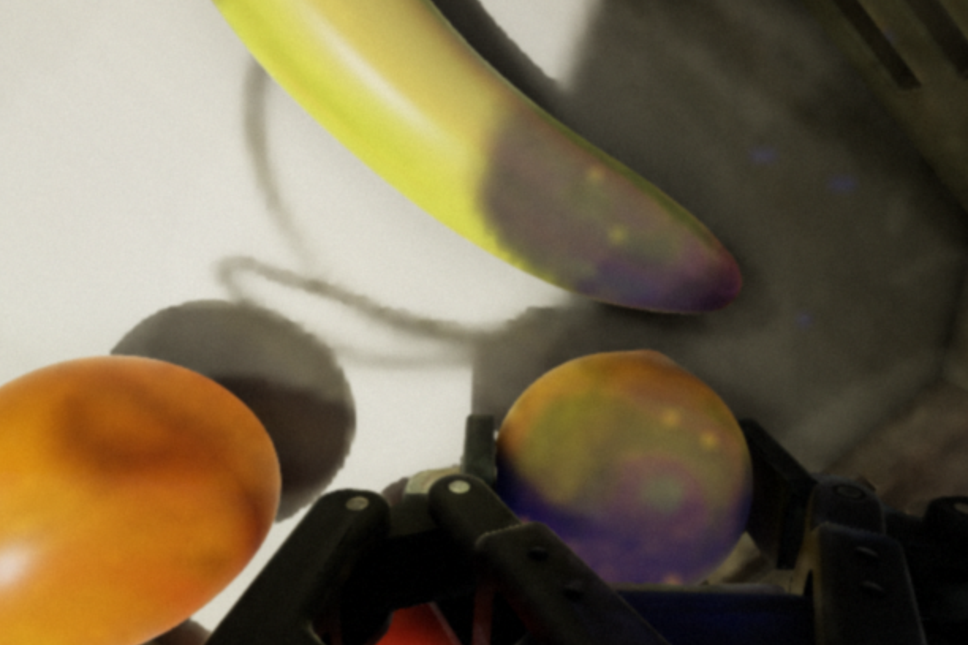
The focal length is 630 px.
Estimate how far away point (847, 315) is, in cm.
17.5
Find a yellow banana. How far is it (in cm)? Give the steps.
Position in the image: (457, 127)
Edge pixels: (364, 164), (476, 50)
Size in the image = √((476 - 364)² + (164 - 50)²) = 160 px
Physical size ≈ 3.3 cm
Distance = focal length × physical size / size in the image = 630 × 3.3 / 160 = 13.0 cm
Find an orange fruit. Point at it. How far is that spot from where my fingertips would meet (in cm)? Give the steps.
Where the fingertips would meet: at (605, 441), depth ≈ 17.2 cm
Orange fruit: at (139, 525), depth ≈ 12.7 cm
Ahead = object depth - fingertip depth = 12.7 - 17.2 = -4.5 cm
Right of the fingertips ≈ -10.1 cm
Down from the fingertips ≈ 1.2 cm
Straight-line distance = √(ahead² + right² + down²) = √((-4.5)² + (-10.1)² + 1.2²) = 11.1 cm
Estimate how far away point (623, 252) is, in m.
0.139
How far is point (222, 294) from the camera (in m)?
0.174
